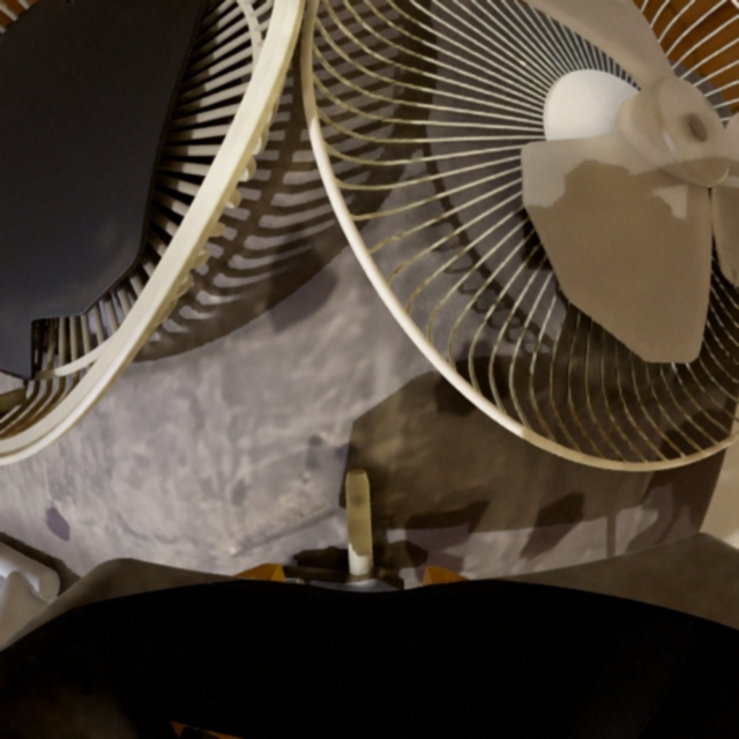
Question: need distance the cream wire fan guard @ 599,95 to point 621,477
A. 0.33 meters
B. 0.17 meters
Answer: B.

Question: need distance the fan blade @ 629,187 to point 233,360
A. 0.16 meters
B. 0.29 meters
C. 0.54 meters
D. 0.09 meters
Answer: A.

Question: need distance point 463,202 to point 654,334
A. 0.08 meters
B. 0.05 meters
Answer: A.

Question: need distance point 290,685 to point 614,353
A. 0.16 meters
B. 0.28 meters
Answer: A.

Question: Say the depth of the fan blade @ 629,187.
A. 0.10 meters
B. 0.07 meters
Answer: A.

